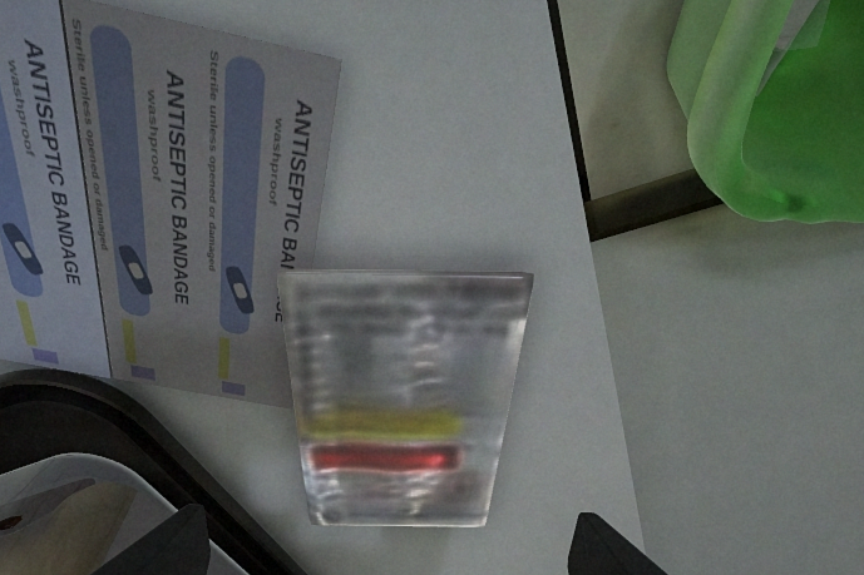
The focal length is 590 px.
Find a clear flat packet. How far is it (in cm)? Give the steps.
Position in the image: (406, 366)
Edges: (293, 397), (510, 399)
Span in the image = √((510 - 293)² + (399 - 397)²) = 217 px
Real span ≈ 5.5 cm
Distance = focal length × real span / span in the image = 590 × 5.5 / 217 = 15.0 cm
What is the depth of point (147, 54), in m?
0.10
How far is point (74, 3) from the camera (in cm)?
9.8
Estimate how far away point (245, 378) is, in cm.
15.1
